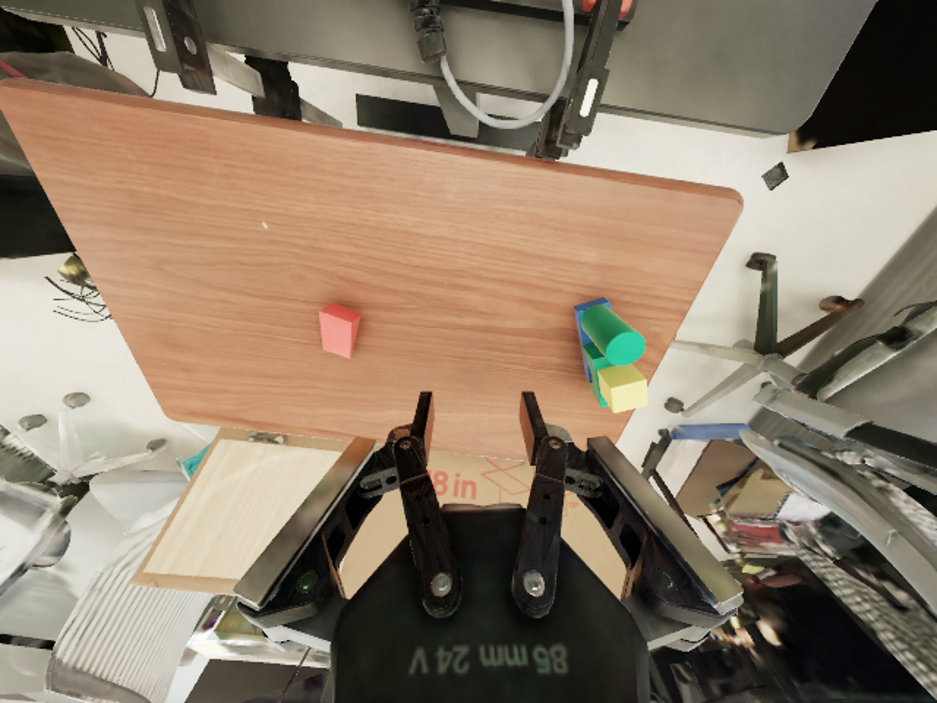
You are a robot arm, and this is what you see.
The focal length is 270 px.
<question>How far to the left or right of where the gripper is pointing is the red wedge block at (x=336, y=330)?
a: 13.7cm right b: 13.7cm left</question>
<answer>b</answer>
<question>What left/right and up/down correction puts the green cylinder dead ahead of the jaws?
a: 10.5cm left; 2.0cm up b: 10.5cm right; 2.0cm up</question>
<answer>b</answer>
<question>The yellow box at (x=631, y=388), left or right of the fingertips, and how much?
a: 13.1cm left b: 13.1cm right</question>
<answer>b</answer>
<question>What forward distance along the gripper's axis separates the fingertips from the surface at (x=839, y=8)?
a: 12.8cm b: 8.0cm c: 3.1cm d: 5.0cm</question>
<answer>a</answer>
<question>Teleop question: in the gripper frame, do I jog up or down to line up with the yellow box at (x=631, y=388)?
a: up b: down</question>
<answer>b</answer>
